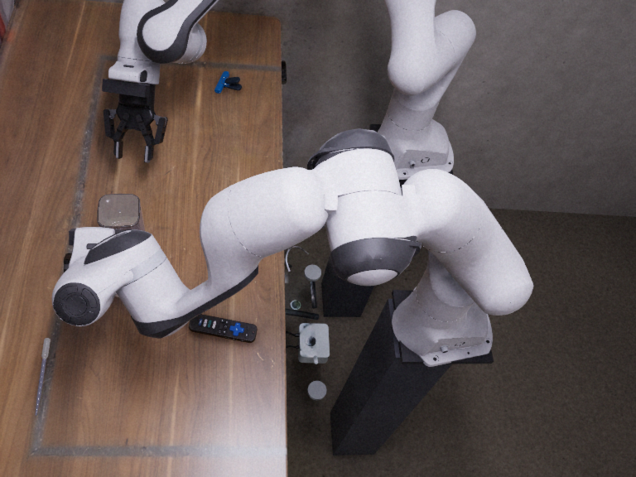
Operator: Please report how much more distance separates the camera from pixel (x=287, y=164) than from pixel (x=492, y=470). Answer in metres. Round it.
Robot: 0.3 metres.
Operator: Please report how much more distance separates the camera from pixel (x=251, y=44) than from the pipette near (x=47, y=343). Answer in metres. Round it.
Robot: 0.6 metres.
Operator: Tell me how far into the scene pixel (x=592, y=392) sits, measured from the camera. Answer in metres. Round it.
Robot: 2.3 metres.
